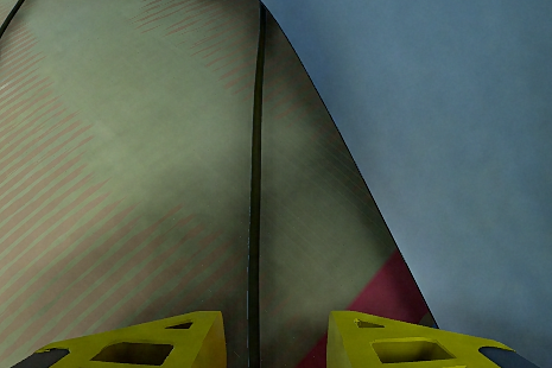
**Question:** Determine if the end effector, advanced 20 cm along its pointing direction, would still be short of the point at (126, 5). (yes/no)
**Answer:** No.

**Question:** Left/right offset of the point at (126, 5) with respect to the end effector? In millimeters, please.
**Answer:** That's 76 mm to the left.

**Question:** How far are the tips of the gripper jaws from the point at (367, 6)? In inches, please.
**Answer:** Close to 2.7 in.

